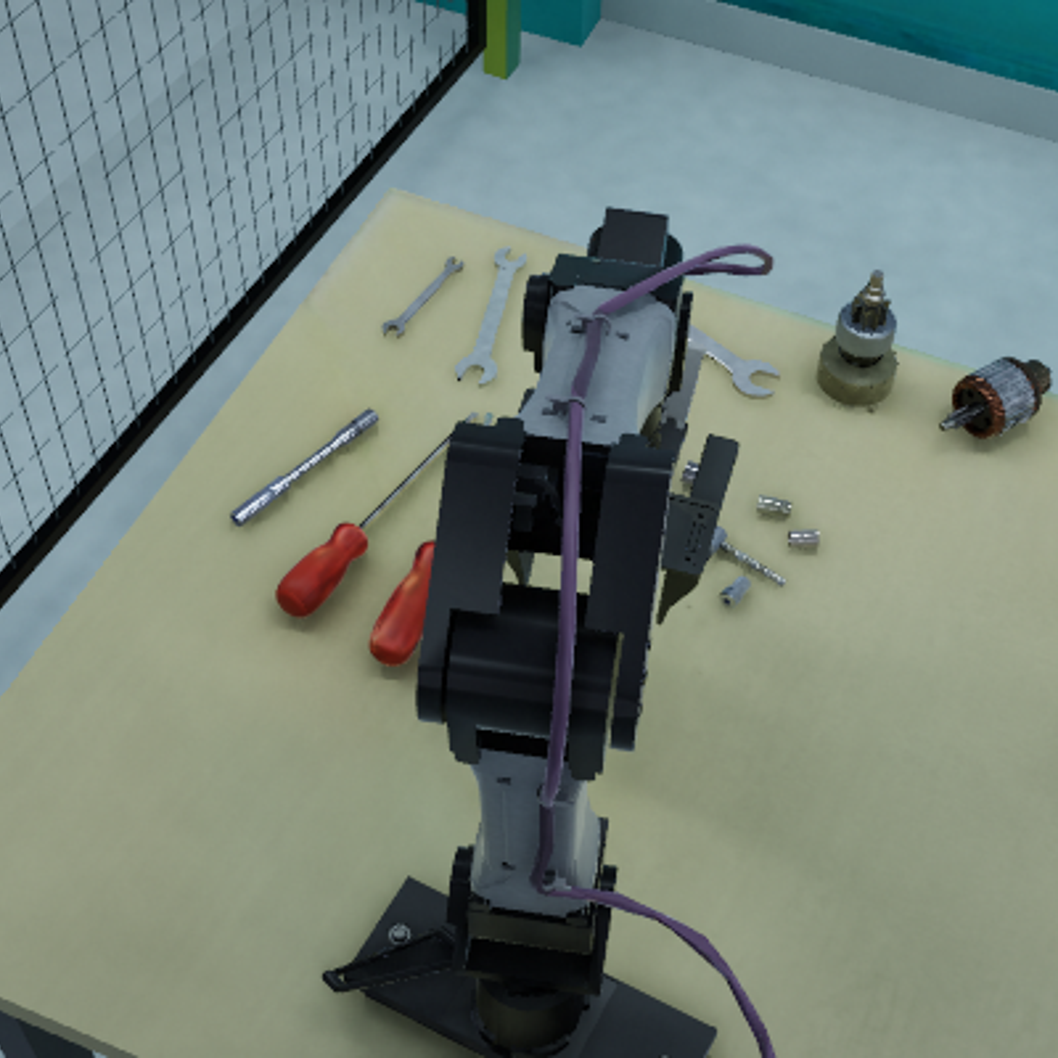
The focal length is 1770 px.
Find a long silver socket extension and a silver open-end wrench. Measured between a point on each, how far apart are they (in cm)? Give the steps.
Long silver socket extension: at (239, 517), depth ≈ 126.2 cm
Silver open-end wrench: at (757, 366), depth ≈ 139.2 cm
Offset across the image ≈ 39.9 cm
Depth offset = 139.2 - 126.2 = 13.0 cm
Total distance = √(offset across the image² + depth offset²) = √(39.9² + 13.0²) = 42.0 cm
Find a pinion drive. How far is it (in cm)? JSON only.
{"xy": [858, 368], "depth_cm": 136.4}
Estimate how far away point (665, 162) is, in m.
2.73
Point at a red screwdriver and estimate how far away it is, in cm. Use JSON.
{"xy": [305, 585], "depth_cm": 120.2}
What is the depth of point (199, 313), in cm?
247.3
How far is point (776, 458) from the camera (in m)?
1.34
